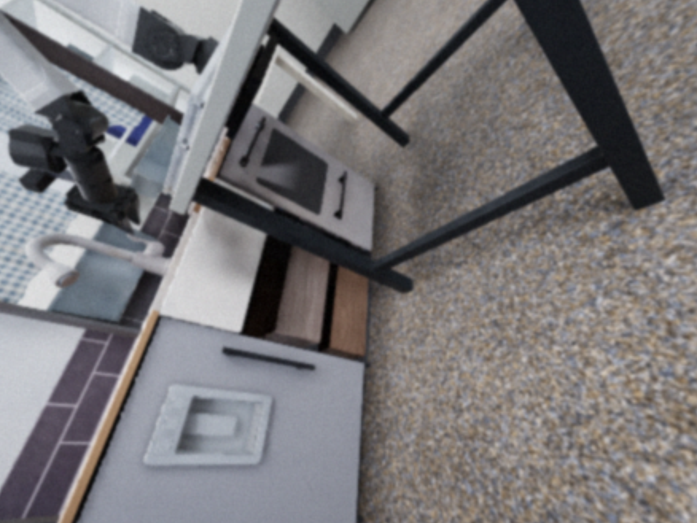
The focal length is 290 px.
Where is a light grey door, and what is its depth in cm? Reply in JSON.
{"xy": [282, 431], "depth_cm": 58.2}
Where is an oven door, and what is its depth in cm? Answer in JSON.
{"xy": [298, 172], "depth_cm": 86.0}
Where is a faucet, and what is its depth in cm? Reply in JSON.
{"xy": [66, 277], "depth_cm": 54.4}
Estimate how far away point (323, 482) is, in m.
0.60
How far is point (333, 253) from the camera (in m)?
0.63
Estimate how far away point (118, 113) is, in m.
0.83
